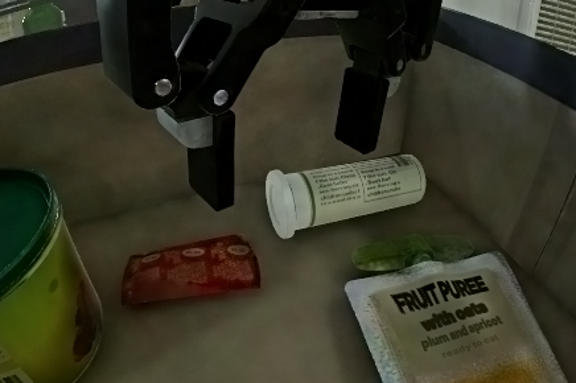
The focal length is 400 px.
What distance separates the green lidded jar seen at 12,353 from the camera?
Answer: approx. 0.108 m
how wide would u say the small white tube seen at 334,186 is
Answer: approx. 0.029 m
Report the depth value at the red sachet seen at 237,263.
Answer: approx. 0.196 m
